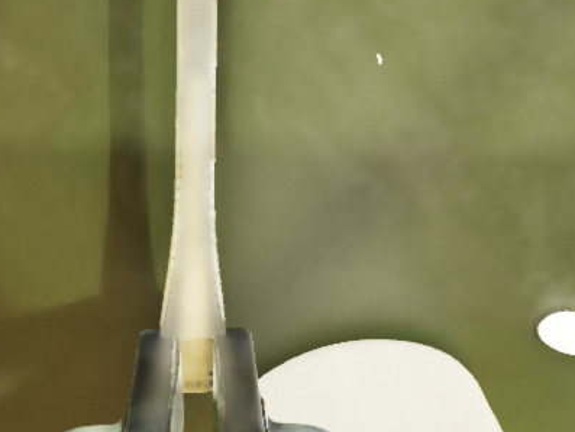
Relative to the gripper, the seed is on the right.
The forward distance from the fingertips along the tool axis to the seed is 3.2 centimetres.
